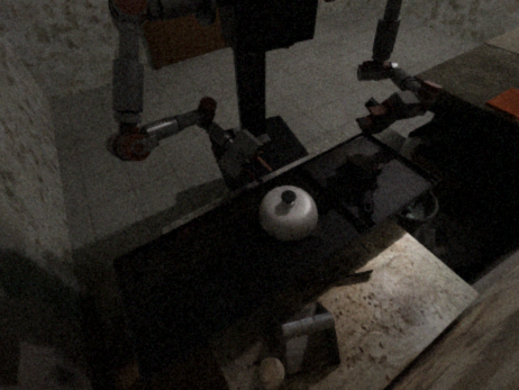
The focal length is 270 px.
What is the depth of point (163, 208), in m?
1.762
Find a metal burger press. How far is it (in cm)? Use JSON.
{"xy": [304, 345], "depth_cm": 61.0}
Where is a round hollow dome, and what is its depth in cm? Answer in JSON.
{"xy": [290, 219], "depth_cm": 69.2}
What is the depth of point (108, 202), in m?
1.816
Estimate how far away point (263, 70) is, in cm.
127.9
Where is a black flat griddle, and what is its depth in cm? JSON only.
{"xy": [181, 274], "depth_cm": 66.6}
